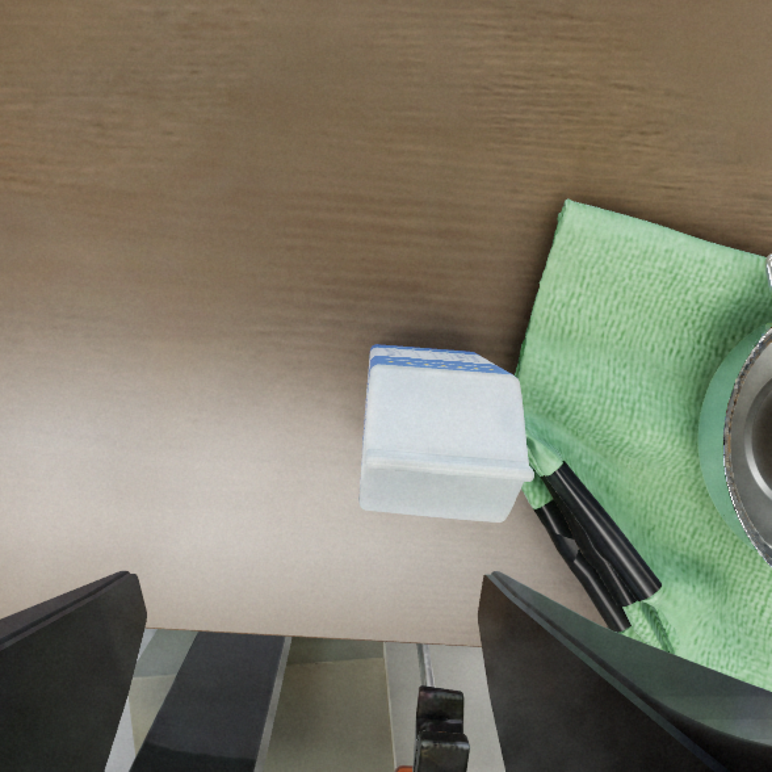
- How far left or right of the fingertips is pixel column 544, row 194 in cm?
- 7.4 cm right.
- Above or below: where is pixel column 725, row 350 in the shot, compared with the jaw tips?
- Above.
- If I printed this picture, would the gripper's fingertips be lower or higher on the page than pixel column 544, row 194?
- Lower.
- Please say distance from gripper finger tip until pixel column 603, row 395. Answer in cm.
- Approx. 16.3 cm.
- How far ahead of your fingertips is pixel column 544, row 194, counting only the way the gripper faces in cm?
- Approx. 17.4 cm.
